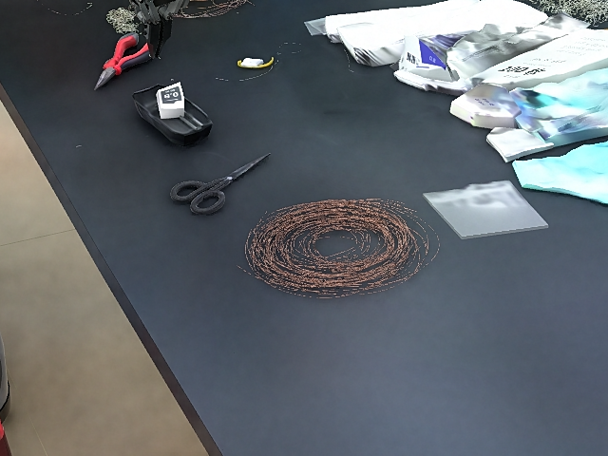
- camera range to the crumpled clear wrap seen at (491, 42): 8 feet
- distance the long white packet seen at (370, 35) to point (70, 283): 3 feet
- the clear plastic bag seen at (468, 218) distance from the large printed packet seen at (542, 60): 1 foot
